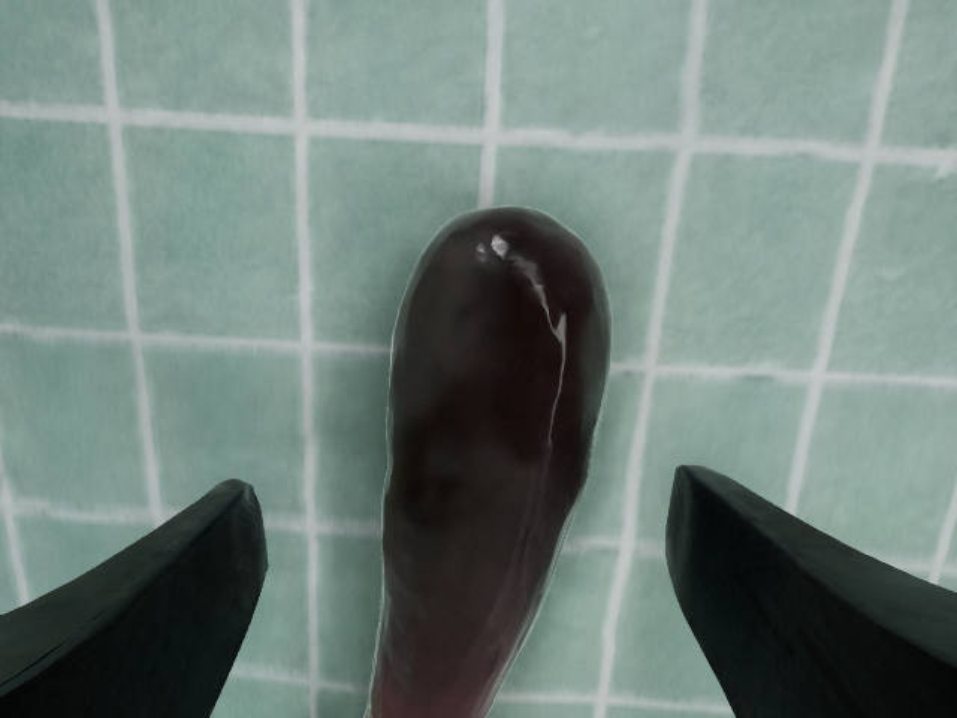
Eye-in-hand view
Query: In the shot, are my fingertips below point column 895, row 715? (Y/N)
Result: N.
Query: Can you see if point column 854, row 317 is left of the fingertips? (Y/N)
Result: N
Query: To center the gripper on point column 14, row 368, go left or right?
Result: The lateral correction needed for point column 14, row 368 is to the left.
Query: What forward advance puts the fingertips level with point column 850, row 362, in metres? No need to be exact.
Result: In the gripper's forward direction, the gap from the tips to point column 850, row 362 measures 0.02 m.
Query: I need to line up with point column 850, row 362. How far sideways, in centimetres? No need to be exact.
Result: With respect to the gripper tips, the lateral displacement of point column 850, row 362 is 8 cm to the right.
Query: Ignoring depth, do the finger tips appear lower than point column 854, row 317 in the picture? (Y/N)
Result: Y.
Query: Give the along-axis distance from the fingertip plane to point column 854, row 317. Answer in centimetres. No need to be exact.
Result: Along where the gripper points, the separation between its tips and point column 854, row 317 is 2 cm.
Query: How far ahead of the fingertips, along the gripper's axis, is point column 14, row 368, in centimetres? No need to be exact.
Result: The remaining forward travel before the fingers are even with point column 14, row 368 is 3 cm.
